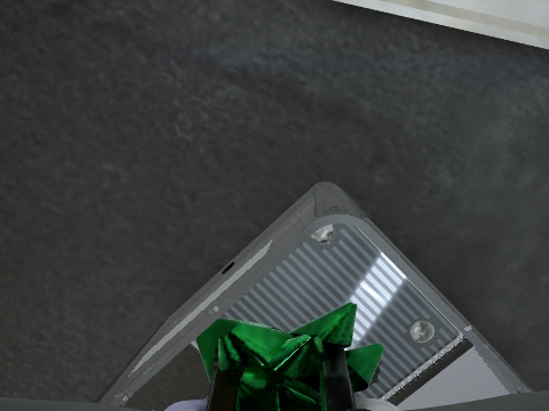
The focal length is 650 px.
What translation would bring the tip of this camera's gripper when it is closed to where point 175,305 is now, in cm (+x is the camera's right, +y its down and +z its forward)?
(-3.8, -1.4, 3.9)

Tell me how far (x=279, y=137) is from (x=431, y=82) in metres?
0.052

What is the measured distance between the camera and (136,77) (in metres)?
0.210

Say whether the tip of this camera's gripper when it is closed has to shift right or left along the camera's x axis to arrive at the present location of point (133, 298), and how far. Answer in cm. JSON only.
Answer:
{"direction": "left", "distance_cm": 5.3}

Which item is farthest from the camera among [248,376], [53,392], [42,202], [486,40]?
[53,392]

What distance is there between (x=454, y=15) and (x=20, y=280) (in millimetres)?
172

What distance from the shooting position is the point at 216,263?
229mm

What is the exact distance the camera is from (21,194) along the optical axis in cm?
22.4

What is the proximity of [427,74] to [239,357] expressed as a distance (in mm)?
106

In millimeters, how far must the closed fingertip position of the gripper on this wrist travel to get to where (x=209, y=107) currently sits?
86

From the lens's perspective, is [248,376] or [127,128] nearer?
[248,376]

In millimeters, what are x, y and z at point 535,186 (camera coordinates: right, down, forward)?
(87, -6, 216)

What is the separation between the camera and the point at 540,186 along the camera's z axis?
0.216 m

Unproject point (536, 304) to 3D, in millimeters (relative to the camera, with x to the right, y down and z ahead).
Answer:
(93, 35, 229)

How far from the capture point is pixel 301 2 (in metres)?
0.202

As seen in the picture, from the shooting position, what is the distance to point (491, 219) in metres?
0.221

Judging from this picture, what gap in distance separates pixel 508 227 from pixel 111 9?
0.487 feet

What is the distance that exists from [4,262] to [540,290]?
0.621 feet

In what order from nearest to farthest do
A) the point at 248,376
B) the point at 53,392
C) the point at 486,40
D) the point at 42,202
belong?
the point at 248,376 < the point at 486,40 < the point at 42,202 < the point at 53,392

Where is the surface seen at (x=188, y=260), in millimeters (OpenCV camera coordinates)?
(-30, 19, 229)

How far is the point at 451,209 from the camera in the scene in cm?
22.0

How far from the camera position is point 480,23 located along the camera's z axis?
19.7 cm

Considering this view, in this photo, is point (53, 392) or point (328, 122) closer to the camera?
point (328, 122)

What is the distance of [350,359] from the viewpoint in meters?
0.185

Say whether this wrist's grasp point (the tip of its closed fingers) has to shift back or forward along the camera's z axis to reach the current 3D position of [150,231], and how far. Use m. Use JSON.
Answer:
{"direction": "forward", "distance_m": 0.031}
